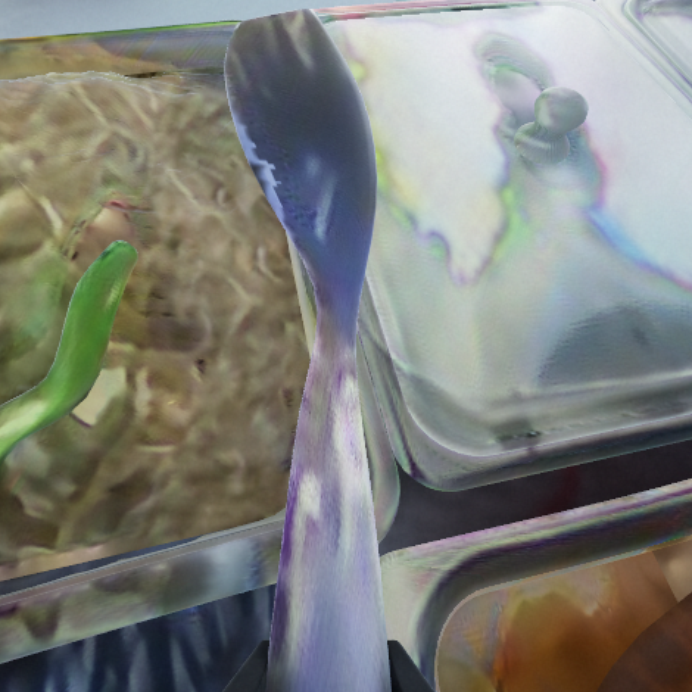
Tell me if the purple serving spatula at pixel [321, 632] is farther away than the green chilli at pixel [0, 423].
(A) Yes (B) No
B

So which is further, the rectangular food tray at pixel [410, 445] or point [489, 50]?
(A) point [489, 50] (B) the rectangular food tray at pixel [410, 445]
A

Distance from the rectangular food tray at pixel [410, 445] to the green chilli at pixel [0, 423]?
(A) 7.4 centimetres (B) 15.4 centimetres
B

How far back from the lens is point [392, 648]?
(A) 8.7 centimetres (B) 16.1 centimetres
A

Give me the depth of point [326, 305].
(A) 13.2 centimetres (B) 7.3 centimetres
A

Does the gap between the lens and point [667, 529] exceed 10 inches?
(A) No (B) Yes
A

